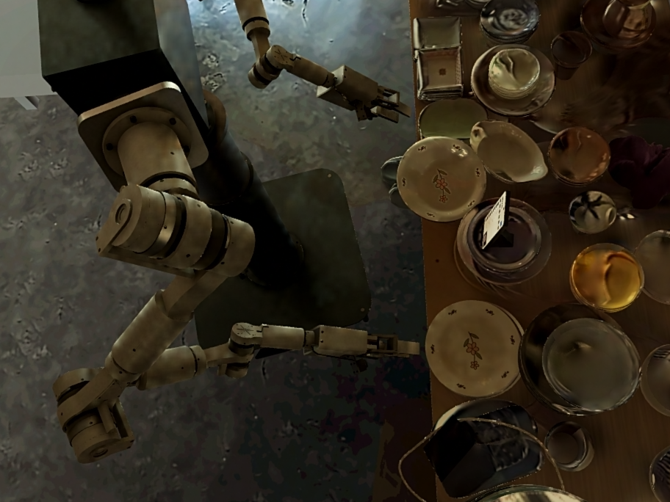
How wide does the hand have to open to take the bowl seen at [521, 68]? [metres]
0.11

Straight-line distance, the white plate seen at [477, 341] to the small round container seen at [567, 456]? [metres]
0.28

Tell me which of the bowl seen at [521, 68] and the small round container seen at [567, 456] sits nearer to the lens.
small round container

